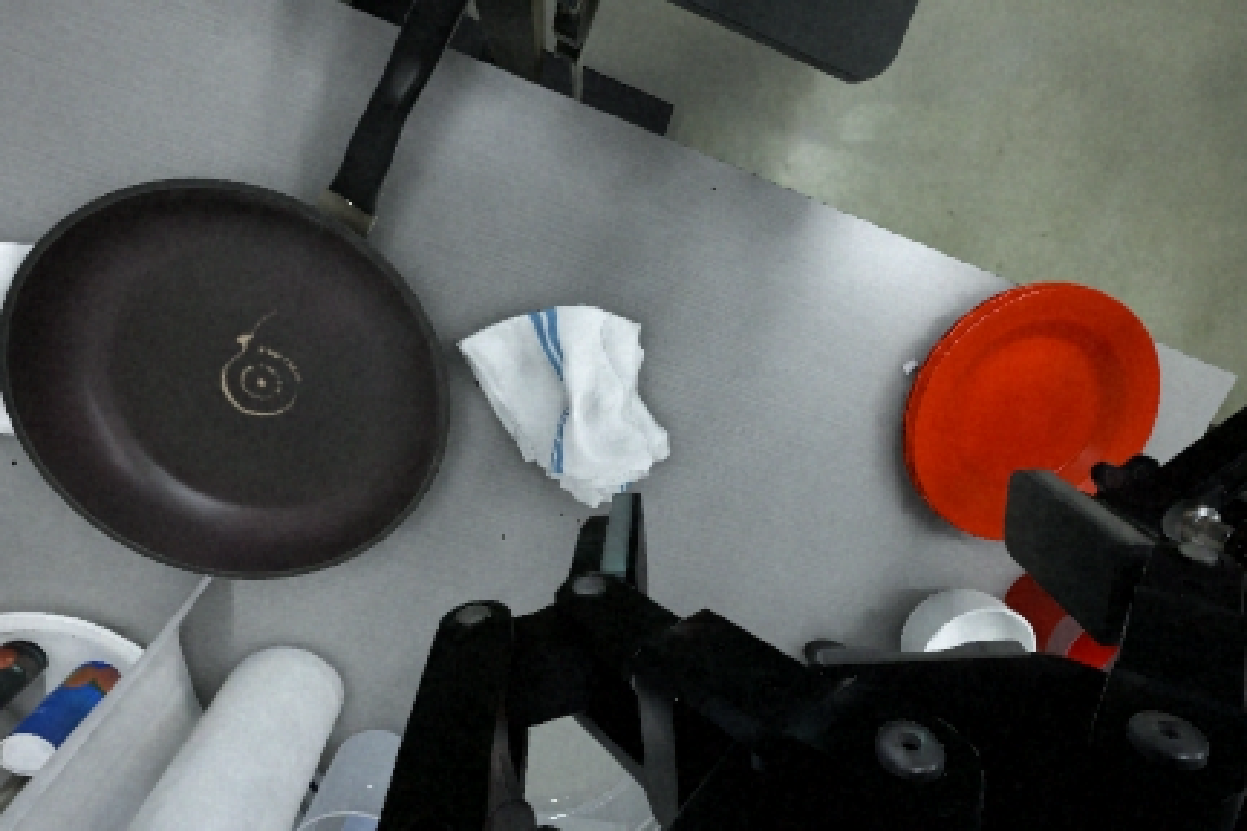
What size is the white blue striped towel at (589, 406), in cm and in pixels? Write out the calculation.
Actual span: about 15.7 cm
Edges: (535, 312), (632, 481)
Apparent span = sqrt((632 - 535)^2 + (481 - 312)^2) = 195 px
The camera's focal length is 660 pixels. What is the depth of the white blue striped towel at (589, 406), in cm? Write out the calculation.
Depth = focal length * actual span / apparent span = 660 * 15.7 / 195 = 53.1 cm
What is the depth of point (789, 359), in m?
0.615
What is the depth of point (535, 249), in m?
0.551
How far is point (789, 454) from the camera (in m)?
0.645
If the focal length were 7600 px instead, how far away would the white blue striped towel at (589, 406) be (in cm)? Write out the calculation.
Depth = focal length * actual span / apparent span = 7600 * 15.7 / 195 = 611.9 cm
